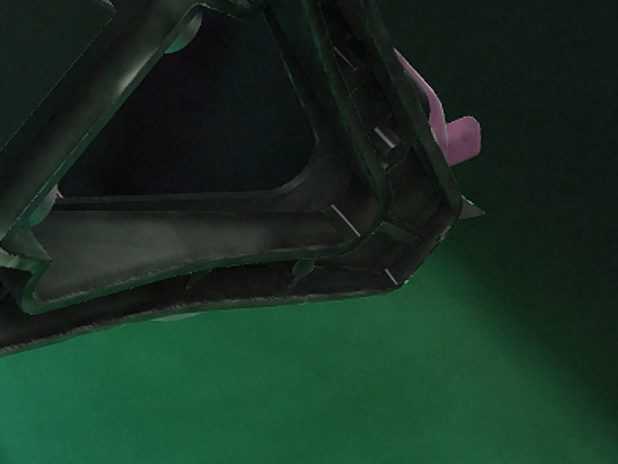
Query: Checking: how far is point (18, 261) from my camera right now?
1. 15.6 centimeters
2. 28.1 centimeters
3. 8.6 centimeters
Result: 2
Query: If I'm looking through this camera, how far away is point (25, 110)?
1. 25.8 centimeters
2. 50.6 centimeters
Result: 1
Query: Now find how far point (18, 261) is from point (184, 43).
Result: 2.5 centimeters.
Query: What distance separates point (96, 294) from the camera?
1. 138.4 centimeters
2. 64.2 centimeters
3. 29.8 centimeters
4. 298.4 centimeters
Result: 3
